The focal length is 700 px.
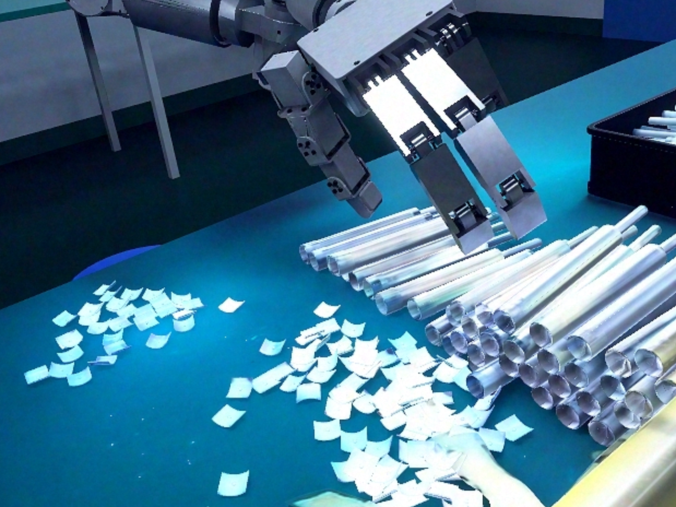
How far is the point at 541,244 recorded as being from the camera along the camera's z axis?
543 mm

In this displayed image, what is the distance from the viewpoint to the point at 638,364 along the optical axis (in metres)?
0.336

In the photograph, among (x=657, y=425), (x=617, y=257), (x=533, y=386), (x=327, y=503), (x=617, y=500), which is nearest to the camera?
(x=617, y=500)

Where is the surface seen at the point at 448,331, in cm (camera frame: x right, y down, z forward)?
(7.1, 5.0, 44.8)

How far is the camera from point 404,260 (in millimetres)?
534

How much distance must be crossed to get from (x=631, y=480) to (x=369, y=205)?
367 millimetres

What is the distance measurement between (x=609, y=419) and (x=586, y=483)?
0.140m

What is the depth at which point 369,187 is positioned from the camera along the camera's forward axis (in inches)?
22.41

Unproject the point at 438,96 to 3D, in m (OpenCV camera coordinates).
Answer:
(0.062, -0.097, 0.428)

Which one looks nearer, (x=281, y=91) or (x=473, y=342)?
(x=473, y=342)

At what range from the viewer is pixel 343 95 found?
1.569ft

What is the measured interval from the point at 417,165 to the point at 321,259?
0.510ft

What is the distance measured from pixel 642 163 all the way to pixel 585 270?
0.688ft

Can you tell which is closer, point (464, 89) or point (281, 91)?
point (464, 89)

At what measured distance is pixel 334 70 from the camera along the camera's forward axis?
474 mm

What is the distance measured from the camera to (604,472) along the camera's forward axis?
0.757 ft

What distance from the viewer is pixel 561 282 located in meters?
0.401
